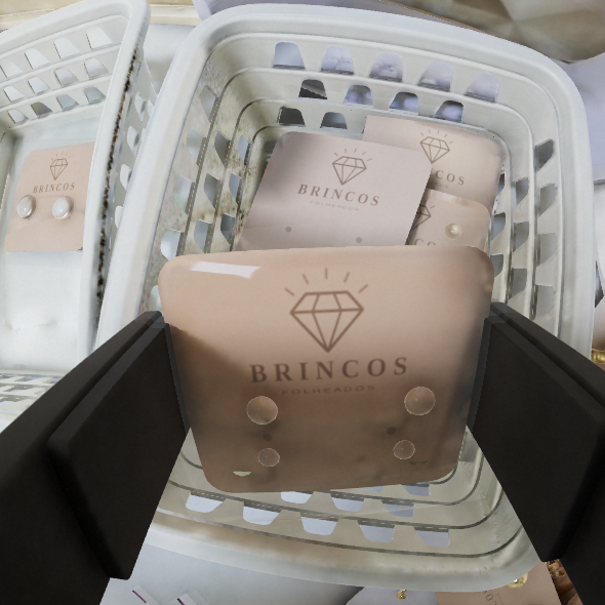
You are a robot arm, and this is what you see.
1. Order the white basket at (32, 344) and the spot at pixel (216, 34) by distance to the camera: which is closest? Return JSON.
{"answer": "spot at pixel (216, 34)"}
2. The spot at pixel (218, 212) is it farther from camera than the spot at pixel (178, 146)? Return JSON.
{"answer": true}
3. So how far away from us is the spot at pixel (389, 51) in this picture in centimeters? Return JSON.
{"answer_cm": 11.1}
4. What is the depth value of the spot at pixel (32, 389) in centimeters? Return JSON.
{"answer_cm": 12.8}
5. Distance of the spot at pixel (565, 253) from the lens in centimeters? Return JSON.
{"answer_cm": 9.6}
